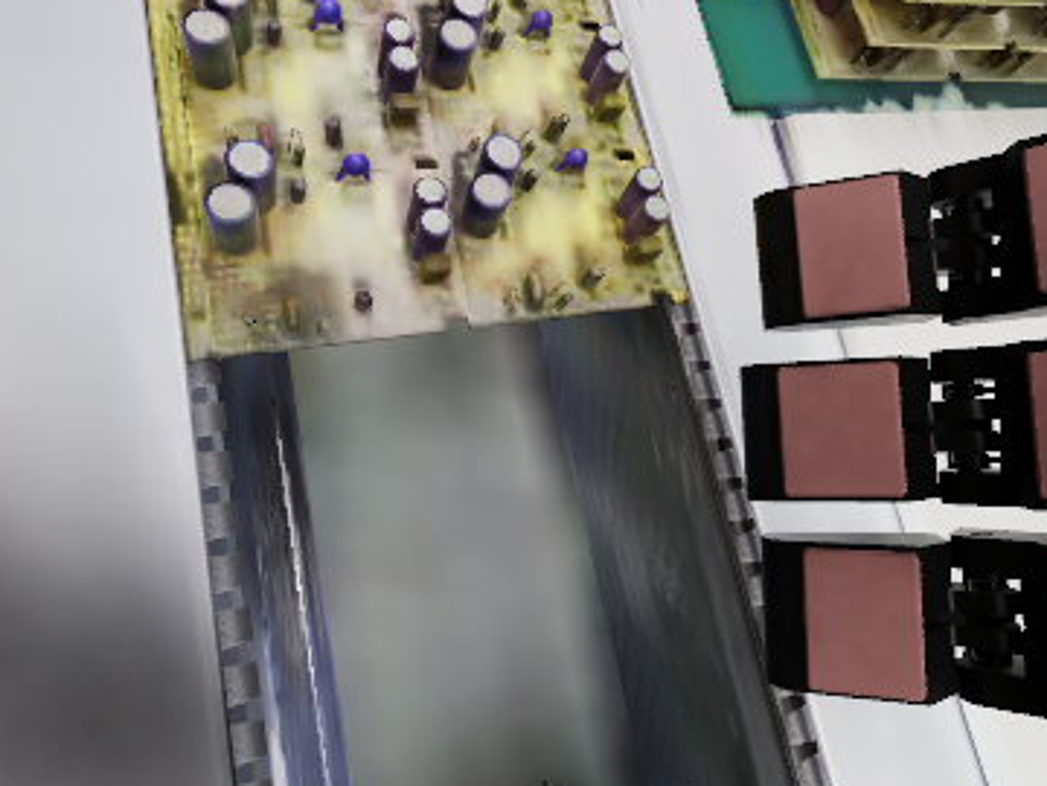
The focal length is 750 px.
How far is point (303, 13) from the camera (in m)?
0.23
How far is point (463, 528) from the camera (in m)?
0.33
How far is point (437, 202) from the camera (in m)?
0.20
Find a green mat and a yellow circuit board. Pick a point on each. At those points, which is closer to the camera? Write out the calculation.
Green mat: at (748, 56), depth ~ 28.0 cm
Yellow circuit board: at (510, 100), depth ~ 24.2 cm
Comparison: 24.2 < 28.0
Closer to the camera: yellow circuit board
